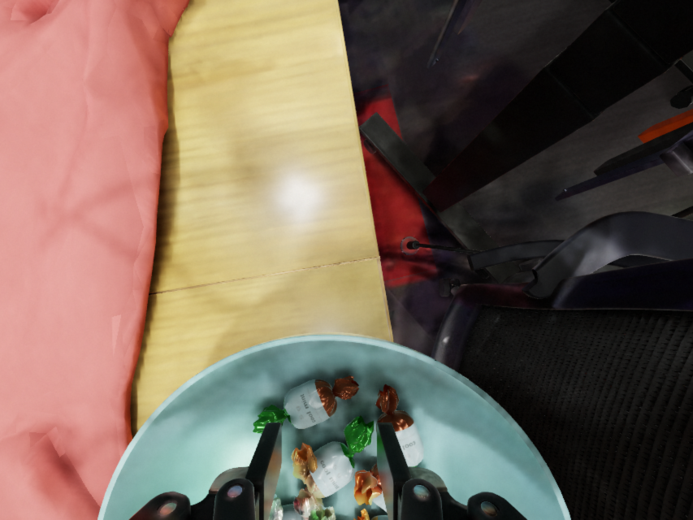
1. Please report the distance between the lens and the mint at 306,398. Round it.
6 inches
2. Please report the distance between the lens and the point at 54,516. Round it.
5 inches
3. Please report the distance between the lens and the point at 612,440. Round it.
9 inches
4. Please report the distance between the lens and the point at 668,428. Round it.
8 inches
